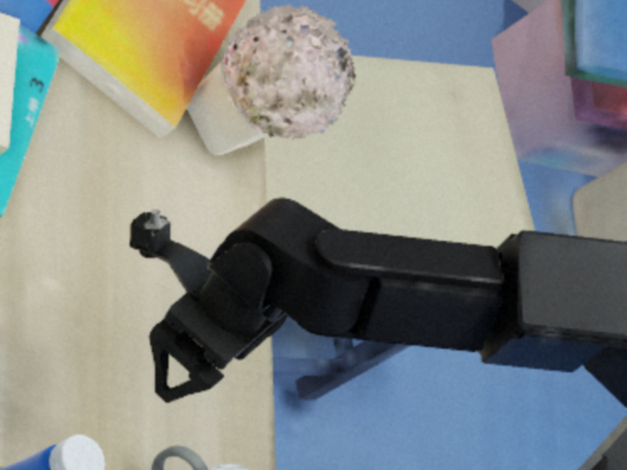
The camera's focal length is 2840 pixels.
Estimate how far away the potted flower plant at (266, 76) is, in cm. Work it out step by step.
True size ~ 15.8 cm
Edge pixels: (197, 90), (352, 59)
Size in pixels = sqrt((352 - 197)**2 + (90 - 59)**2) = 158 px
Distance = focal length * true size / size in pixels = 2840 * 15.8 / 158 = 284.0 cm
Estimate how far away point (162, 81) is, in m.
2.74
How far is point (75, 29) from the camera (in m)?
2.71
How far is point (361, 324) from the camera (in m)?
2.24
